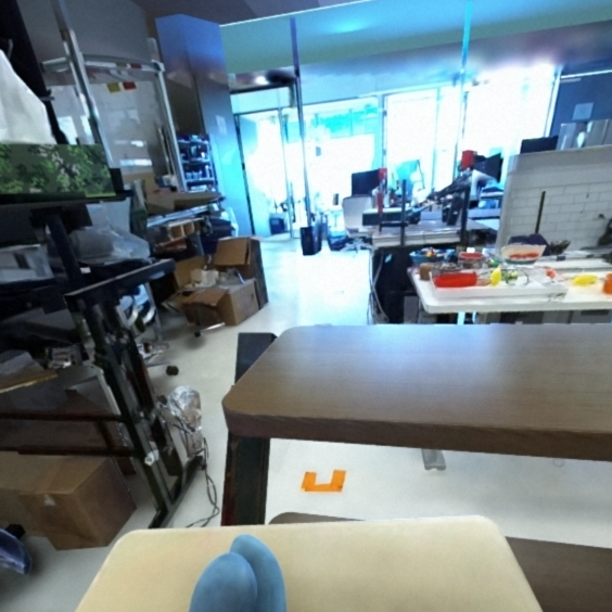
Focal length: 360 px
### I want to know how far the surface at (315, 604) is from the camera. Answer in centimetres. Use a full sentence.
The estimated depth of the surface at (315, 604) from the camera is 9.2 centimetres.

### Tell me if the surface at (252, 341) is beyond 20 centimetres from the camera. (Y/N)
Y.

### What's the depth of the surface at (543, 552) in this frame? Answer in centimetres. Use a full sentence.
The surface at (543, 552) has a depth from the camera of 20.2 centimetres.

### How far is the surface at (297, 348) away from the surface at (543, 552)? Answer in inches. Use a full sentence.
The vector from the surface at (297, 348) to the surface at (543, 552) has a length of 8.8 inches.

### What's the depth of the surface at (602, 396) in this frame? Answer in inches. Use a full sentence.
The surface at (602, 396) appears at a camera distance of 6.5 inches.

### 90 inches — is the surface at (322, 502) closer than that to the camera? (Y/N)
Y.

